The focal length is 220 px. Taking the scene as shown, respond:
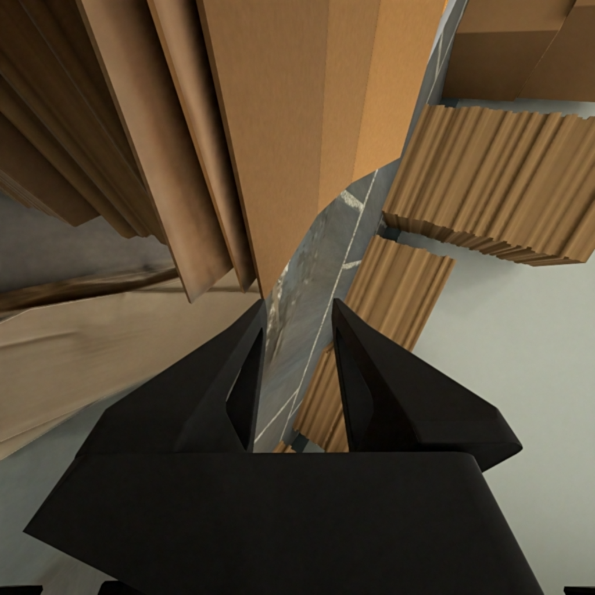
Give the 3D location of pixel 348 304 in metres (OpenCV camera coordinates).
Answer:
(0.372, 0.053, 1.631)

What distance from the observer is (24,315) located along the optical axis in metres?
0.176

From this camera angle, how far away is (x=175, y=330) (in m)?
0.318

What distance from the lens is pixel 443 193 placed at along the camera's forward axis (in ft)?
4.423

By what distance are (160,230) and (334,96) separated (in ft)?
0.427

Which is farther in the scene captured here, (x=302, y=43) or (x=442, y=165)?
(x=442, y=165)

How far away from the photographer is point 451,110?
1303 mm

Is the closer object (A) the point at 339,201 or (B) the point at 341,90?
(B) the point at 341,90

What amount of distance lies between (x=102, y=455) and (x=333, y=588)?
0.131ft

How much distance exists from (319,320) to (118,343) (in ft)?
3.357

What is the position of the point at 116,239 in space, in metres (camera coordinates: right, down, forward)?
(-0.204, -0.065, 0.251)

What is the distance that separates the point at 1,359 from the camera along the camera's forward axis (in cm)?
17.5

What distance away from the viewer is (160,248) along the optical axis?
298 mm

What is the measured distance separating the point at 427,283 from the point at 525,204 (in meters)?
0.616

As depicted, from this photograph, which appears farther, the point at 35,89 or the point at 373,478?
the point at 35,89

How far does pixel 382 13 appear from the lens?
0.469ft

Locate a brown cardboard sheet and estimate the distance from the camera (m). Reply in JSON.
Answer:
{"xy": [47, 187], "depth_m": 0.099}

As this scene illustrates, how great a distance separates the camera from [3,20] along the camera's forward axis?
6.2cm
